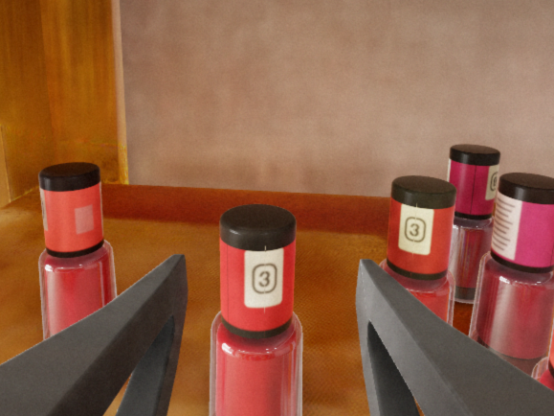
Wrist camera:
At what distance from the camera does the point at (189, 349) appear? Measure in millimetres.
193 mm.

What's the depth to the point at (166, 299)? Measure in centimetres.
9.8 cm.

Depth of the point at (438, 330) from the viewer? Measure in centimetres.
7.8 cm.

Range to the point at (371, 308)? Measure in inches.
4.0 in.

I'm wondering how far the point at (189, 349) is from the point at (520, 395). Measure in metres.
0.151 m.

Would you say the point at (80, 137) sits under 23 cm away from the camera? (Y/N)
N.

